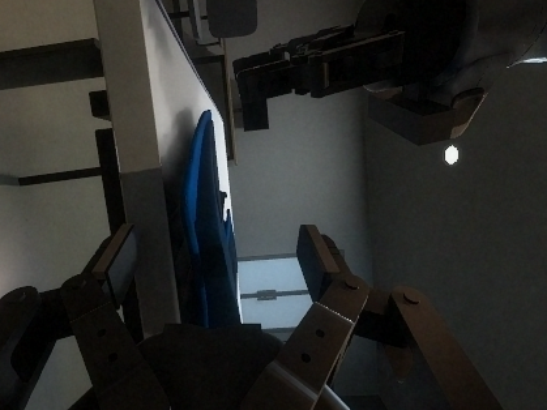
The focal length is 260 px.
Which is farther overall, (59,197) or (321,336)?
(59,197)

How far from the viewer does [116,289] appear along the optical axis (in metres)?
0.10

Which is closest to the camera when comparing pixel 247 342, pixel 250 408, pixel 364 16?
pixel 250 408

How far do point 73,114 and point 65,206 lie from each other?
1.527ft

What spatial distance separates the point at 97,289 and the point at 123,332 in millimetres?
27

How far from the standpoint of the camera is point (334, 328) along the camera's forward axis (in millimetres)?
80

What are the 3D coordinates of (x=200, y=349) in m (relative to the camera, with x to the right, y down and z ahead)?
(-0.022, 0.042, 0.074)

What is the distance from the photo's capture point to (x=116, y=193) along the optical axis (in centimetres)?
19.7

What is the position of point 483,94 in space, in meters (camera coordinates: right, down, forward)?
(0.161, -0.089, 0.241)

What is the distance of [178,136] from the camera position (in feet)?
0.71

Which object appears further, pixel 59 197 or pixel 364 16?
pixel 59 197

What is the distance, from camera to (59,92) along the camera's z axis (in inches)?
39.83

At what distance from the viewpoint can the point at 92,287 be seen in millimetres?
85

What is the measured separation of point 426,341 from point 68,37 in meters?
1.71

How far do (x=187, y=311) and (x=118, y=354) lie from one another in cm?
14.6

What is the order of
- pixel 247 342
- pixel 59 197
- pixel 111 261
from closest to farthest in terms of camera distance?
1. pixel 247 342
2. pixel 111 261
3. pixel 59 197

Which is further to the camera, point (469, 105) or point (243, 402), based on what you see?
point (469, 105)

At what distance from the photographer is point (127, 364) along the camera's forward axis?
6.1cm

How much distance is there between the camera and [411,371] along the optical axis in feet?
0.29

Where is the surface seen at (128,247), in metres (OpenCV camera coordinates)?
(-0.070, 0.020, 0.114)

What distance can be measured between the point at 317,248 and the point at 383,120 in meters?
0.21

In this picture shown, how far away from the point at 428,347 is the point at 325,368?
0.114ft

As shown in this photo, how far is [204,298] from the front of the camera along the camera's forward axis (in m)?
0.14
